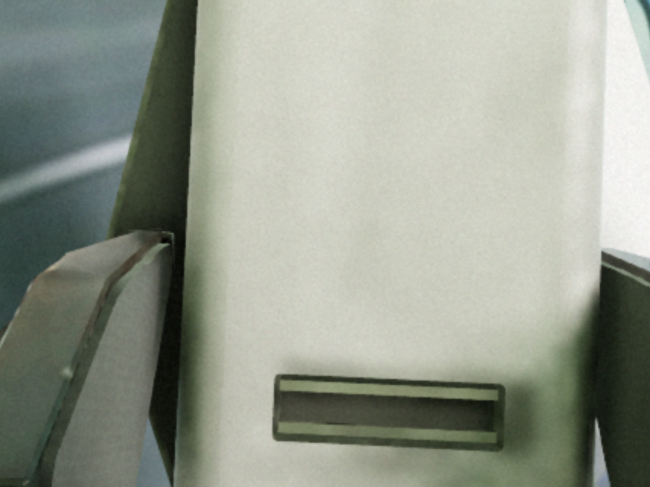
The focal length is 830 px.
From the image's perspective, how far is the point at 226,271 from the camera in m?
0.095

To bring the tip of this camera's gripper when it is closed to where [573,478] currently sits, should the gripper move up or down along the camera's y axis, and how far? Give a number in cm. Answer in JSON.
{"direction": "down", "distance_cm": 2.5}

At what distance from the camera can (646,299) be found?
0.089 meters

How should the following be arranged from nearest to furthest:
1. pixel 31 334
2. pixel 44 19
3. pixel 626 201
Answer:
pixel 31 334 < pixel 44 19 < pixel 626 201

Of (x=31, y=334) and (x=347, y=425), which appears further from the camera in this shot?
(x=347, y=425)

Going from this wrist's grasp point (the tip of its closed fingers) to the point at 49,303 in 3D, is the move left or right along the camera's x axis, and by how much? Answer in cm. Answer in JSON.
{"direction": "left", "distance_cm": 3.3}

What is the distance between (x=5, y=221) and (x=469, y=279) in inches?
4.44

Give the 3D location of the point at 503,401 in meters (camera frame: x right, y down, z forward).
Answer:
(0.020, 0.018, 0.095)

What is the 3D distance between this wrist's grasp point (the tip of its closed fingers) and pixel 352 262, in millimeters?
18

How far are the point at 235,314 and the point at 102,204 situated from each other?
10.7cm

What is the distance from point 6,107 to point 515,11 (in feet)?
0.399

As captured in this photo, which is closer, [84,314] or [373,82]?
[84,314]

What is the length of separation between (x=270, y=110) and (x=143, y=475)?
0.377 ft

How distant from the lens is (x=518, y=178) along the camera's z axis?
9.5 centimetres

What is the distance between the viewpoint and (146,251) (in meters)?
0.098

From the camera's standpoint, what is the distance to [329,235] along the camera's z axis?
9.5cm

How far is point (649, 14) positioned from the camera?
0.611m

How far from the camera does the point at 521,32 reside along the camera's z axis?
9.6 centimetres

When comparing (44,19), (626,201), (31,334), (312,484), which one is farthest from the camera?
(626,201)

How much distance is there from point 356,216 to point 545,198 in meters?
0.022

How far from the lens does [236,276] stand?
0.095 m

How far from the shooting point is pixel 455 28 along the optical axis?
3.78 inches

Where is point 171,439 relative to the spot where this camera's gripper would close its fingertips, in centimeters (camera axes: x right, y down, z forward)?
(-2.9, 2.5, 0.2)

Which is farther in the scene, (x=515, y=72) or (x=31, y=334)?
(x=515, y=72)

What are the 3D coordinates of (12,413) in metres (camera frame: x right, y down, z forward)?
(-0.024, 0.013, 0.064)

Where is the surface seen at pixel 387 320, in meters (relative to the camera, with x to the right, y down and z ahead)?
(0.007, 0.009, 0.095)

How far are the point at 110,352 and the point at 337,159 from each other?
0.112 feet
